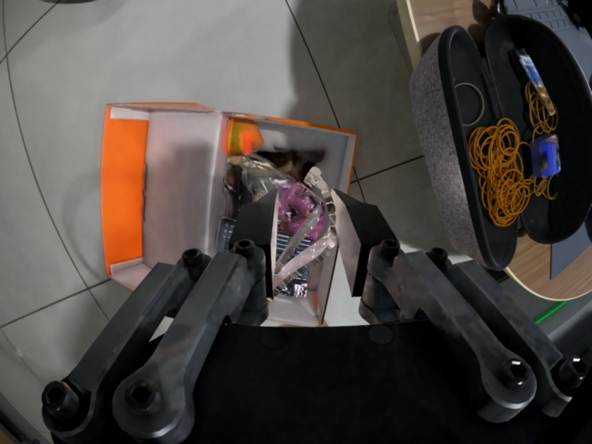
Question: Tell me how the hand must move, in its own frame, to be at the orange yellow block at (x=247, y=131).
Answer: 65 mm left, then 15 mm down, then 258 mm forward

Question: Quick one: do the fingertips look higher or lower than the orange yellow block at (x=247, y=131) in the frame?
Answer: lower

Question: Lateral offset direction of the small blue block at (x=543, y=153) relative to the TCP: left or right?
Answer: right

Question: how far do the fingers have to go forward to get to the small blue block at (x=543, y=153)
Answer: 17 mm

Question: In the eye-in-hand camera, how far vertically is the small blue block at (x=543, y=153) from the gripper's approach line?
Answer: 28 mm up

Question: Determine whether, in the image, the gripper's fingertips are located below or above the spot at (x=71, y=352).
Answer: above

